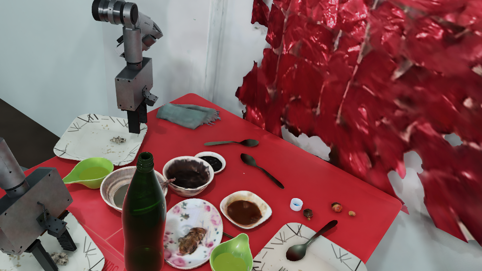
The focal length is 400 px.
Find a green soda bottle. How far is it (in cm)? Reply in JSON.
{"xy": [151, 228], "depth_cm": 70.9}
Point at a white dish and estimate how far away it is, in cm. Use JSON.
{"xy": [251, 207], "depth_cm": 98.6}
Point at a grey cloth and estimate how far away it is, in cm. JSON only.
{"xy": [176, 111], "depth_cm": 127.6}
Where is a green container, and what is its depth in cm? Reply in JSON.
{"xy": [89, 170], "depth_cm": 99.7}
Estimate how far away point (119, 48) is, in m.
1.175
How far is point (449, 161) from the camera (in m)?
0.986
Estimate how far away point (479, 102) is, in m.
0.889
